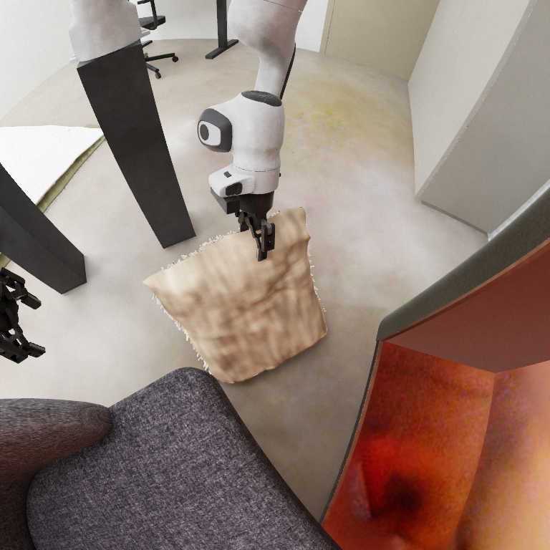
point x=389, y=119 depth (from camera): 150 cm
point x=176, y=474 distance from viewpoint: 33 cm
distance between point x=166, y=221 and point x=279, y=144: 59 cm
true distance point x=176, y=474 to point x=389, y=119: 203 cm
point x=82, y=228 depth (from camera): 102 cm
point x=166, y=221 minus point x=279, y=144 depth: 45 cm
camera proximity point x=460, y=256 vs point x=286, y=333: Point x=286, y=333
